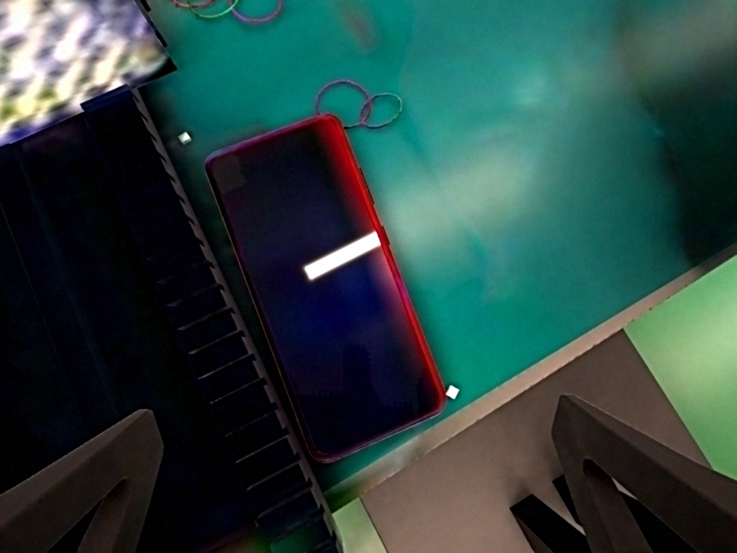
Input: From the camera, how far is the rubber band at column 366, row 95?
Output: ~25.0 centimetres
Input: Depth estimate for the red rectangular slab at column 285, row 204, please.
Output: ~22.6 centimetres
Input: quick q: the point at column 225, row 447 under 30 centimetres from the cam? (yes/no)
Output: yes
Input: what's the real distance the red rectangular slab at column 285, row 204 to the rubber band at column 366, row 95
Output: ~8.5 centimetres
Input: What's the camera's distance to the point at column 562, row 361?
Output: ~22.9 centimetres
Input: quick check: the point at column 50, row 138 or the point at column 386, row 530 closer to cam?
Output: the point at column 50, row 138
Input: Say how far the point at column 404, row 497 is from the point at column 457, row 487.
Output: ~10.0 centimetres
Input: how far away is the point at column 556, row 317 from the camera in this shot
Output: ~23.1 centimetres
